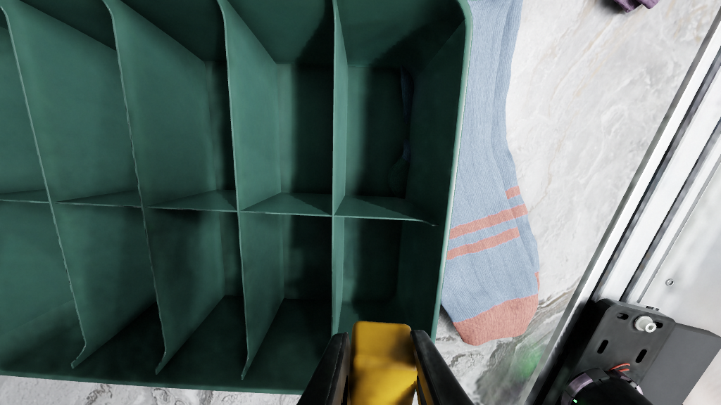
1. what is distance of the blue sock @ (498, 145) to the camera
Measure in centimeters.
roughly 19.6cm
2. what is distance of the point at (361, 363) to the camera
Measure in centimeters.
roughly 7.9cm
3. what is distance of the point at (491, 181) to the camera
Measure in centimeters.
roughly 19.8cm
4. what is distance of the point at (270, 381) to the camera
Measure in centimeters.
roughly 15.3cm
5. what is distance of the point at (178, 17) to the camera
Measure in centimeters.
roughly 13.4cm
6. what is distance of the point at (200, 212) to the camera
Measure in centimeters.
roughly 18.9cm
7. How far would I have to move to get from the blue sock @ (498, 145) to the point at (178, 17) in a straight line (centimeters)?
roughly 24.0cm
